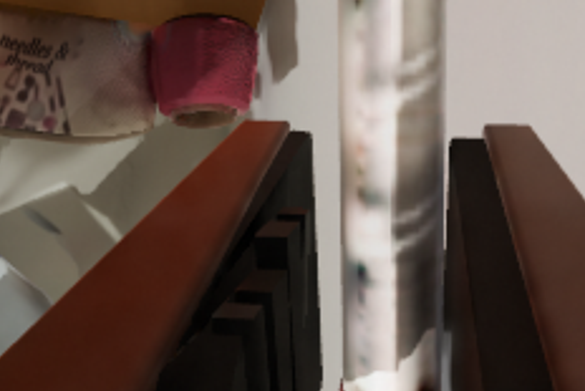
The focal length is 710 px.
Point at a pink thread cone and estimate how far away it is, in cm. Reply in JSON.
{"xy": [223, 84], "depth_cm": 59.1}
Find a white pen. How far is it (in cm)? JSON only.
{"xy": [399, 309], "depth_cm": 6.3}
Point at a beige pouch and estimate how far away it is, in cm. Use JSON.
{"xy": [49, 79], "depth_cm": 56.0}
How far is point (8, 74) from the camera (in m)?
0.545
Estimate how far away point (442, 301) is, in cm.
6.6
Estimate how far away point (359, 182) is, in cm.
6.2
